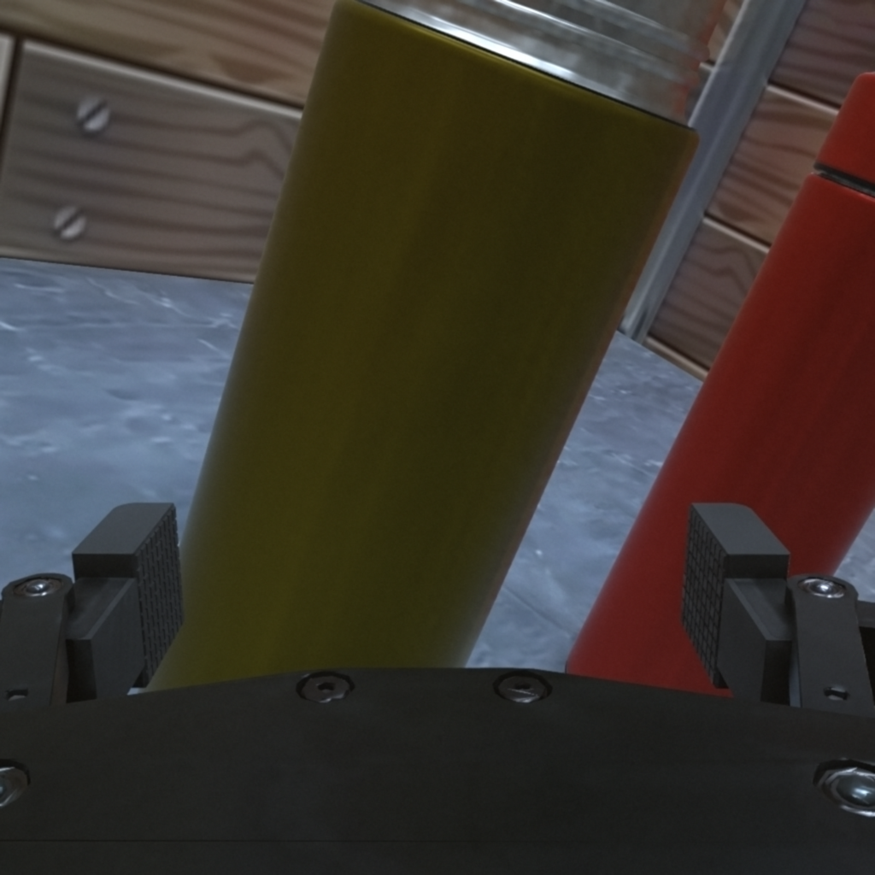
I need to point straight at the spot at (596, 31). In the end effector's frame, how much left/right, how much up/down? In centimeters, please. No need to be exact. 2 cm right and 7 cm up
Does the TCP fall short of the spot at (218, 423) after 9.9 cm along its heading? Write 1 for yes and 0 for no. 0
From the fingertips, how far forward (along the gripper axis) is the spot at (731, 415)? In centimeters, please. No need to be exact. about 16 cm
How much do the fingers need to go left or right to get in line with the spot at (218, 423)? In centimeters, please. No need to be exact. 4 cm left
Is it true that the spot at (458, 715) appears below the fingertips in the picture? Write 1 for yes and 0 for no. 1
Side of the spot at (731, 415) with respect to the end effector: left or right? right
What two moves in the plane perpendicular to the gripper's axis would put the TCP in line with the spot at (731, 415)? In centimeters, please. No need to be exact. 9 cm right and 2 cm down
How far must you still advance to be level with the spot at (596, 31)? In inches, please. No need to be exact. about 1 in
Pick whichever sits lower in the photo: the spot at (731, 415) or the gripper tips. the gripper tips
